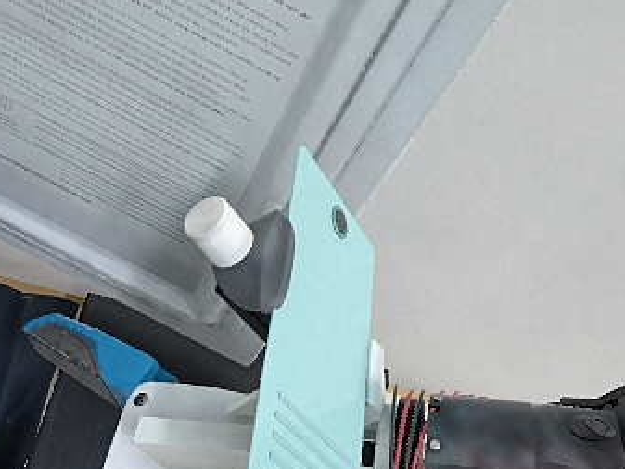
depth from camera for the spot at pixel <34, 314>
Answer:
0.574 m.
Estimate the camera's range to the spot at pixel <165, 132>.
Answer:
0.414 m.
Find the distance between the spot at pixel <60, 397> and the camera.
Answer:
0.550 m.
How far does the spot at pixel <156, 106> lie from the point of view of this shot?
Answer:
0.402 m.
